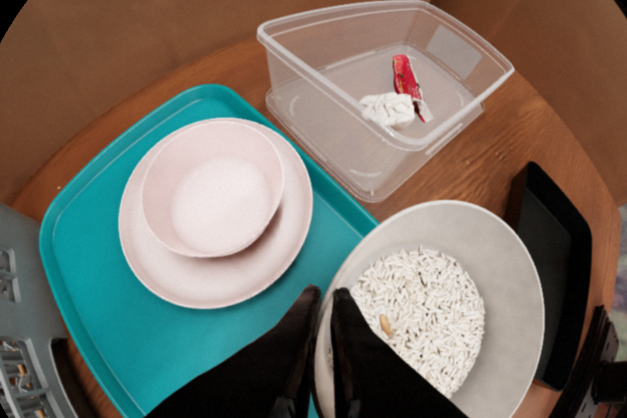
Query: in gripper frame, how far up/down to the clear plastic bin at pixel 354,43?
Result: 0.153 metres up.
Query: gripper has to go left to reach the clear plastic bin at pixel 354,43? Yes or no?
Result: No.
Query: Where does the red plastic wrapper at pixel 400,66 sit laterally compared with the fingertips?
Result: 0.092 metres to the right.
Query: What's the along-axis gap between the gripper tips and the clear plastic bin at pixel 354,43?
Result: 0.288 metres.
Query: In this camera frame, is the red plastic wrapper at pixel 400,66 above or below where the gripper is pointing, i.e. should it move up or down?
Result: Up.
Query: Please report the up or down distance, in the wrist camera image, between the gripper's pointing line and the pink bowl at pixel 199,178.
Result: 0.006 metres up.
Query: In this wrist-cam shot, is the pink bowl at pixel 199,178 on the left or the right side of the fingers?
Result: Left.
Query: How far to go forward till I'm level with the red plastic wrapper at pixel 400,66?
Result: 0.309 metres.
